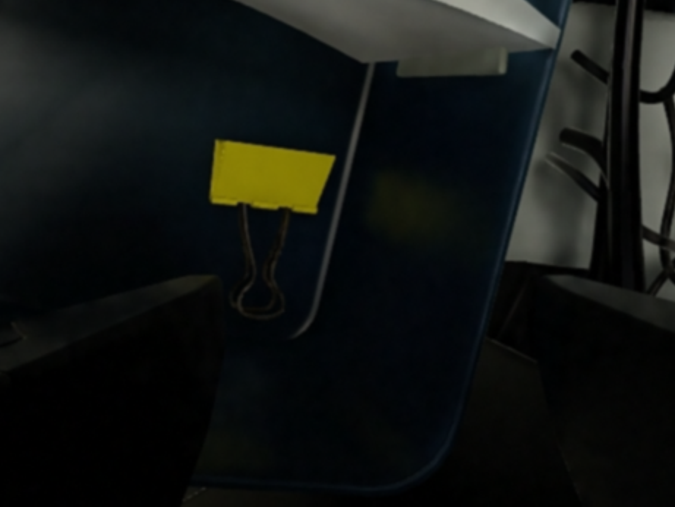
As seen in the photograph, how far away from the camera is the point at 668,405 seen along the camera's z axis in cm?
6.6

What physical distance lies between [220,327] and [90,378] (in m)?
0.038

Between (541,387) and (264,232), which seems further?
(264,232)

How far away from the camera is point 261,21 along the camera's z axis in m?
0.239

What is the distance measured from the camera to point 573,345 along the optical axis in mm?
86

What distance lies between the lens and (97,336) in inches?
2.64

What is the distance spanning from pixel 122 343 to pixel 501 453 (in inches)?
5.76

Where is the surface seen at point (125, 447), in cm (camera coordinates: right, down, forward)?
(-1.9, 1.8, 7.3)

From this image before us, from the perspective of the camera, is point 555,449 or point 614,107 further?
point 614,107

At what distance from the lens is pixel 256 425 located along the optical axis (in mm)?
184

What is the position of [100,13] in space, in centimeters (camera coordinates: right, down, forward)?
(-6.5, -6.6, 22.3)

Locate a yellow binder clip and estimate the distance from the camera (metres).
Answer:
(255,167), 0.234 metres

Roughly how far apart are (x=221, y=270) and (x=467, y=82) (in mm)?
98

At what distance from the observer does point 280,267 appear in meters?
0.254

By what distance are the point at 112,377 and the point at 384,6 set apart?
12.6 centimetres

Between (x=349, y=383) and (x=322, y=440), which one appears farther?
(x=349, y=383)

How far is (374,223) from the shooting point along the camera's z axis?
0.762 ft

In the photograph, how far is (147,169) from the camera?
0.234m
